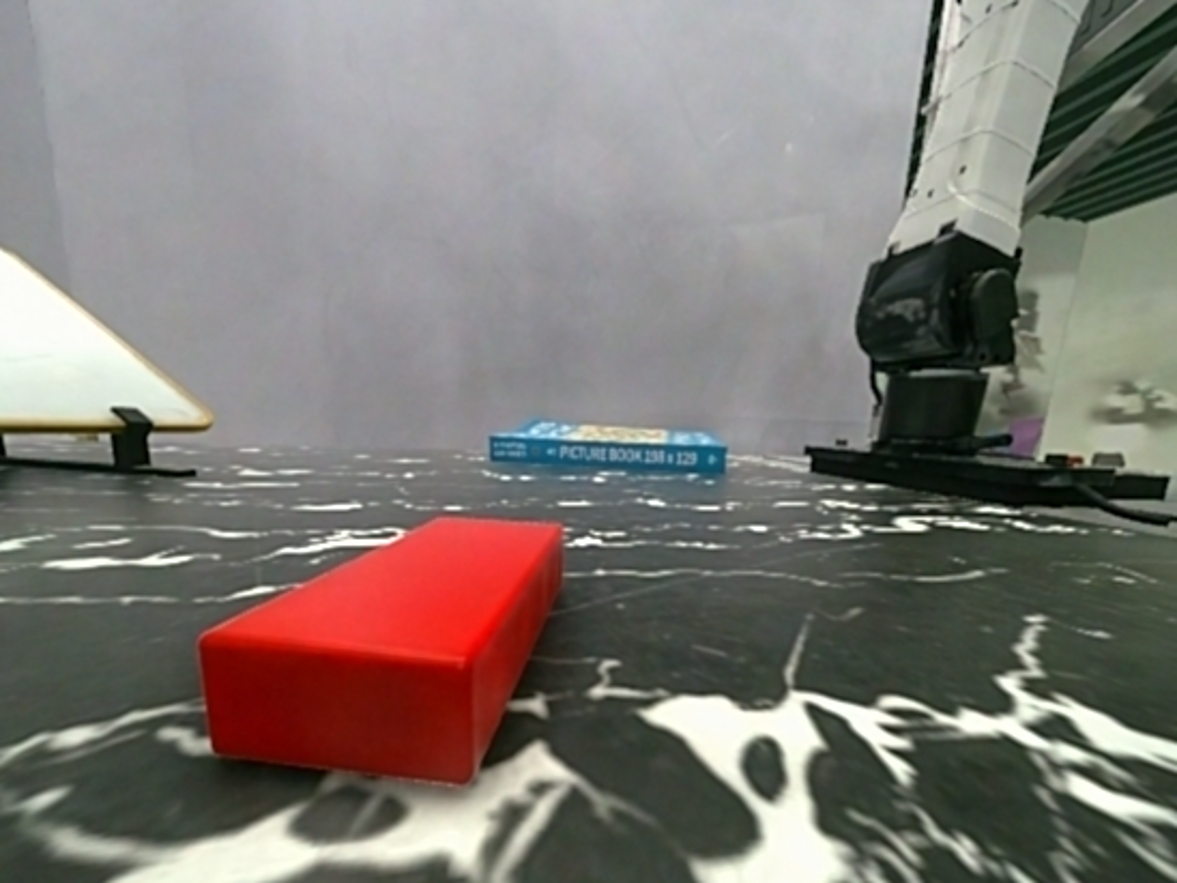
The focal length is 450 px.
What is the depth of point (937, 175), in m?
0.311
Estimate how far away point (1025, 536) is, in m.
0.171
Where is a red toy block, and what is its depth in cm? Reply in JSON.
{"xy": [465, 609], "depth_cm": 5.3}
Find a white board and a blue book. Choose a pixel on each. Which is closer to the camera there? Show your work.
White board: pixel (28, 349), depth ≈ 23.8 cm
Blue book: pixel (522, 447), depth ≈ 37.9 cm
Depths: 23.8 < 37.9
Answer: white board
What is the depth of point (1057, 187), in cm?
51.5
